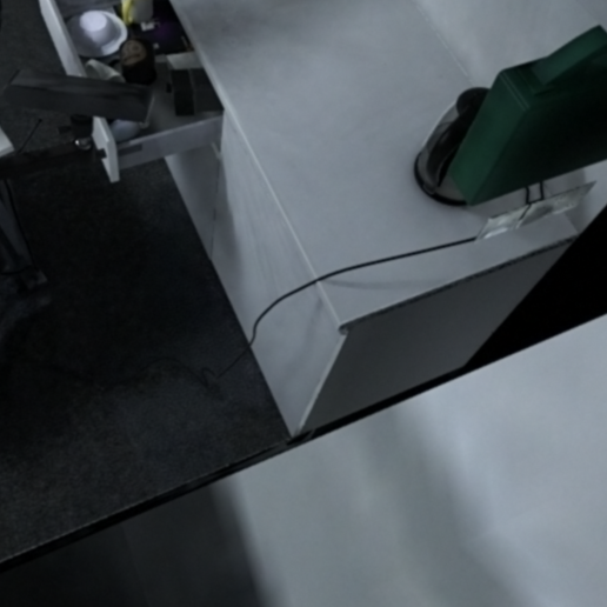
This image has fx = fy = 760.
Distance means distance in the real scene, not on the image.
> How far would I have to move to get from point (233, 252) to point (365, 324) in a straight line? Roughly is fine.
0.7 meters
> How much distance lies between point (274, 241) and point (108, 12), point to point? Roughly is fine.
0.8 meters
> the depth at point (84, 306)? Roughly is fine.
2.4 meters
